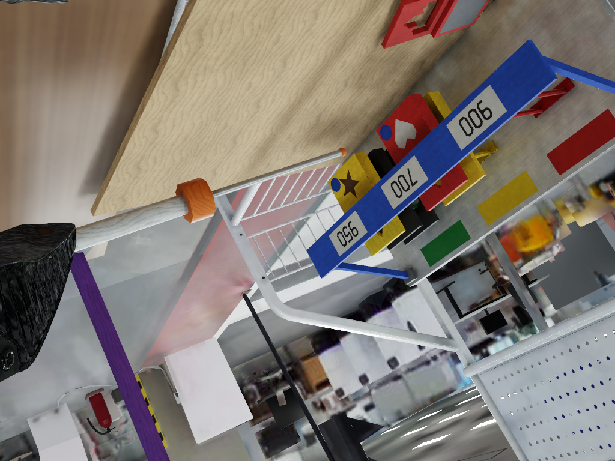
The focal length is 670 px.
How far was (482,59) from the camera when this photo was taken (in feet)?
2.403

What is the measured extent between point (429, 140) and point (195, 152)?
0.240 m

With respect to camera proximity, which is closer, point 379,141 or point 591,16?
point 591,16

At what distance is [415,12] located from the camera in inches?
24.49

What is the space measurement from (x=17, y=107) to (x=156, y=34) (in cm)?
12.5

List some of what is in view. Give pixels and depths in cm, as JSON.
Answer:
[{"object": "red container", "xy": [457, 14], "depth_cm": 65.3}]

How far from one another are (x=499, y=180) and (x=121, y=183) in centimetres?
40.9

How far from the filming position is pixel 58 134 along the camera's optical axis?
0.595m

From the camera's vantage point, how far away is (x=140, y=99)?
0.605m

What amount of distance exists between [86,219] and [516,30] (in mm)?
518

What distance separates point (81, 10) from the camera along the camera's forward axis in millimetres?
470

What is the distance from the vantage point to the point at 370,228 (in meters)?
0.729

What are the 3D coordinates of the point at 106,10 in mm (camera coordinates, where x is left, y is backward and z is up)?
(144, -482, 158)

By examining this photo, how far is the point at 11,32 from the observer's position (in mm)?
458

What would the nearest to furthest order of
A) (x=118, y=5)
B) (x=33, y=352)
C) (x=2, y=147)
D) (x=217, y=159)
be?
(x=33, y=352) < (x=118, y=5) < (x=2, y=147) < (x=217, y=159)

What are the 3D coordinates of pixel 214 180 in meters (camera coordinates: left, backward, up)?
(0.109, -0.786, 0.058)

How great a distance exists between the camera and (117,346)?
788 mm

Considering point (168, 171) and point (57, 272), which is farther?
point (168, 171)
